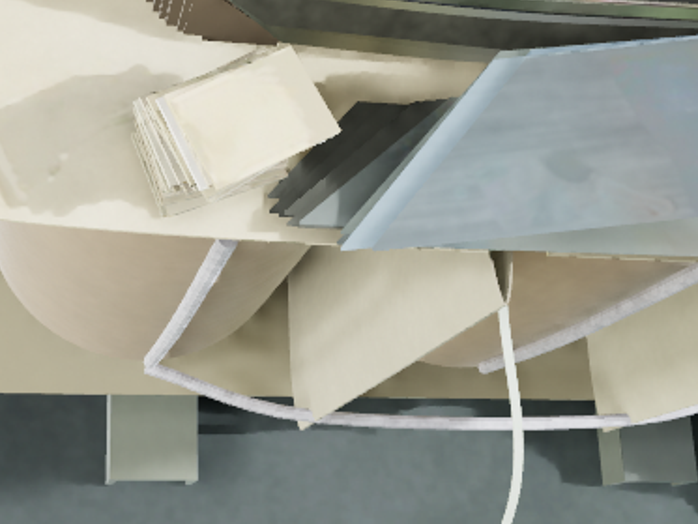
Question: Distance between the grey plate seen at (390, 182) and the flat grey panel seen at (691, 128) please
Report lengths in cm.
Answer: 12.7

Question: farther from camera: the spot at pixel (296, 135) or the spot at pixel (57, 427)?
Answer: spot at pixel (57, 427)

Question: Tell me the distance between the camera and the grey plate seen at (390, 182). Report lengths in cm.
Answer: 51.1

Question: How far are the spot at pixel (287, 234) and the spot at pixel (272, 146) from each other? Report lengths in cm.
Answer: 6.9

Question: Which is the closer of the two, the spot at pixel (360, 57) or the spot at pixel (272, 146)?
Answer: spot at pixel (272, 146)

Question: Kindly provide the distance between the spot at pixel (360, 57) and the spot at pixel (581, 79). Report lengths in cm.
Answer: 10.5

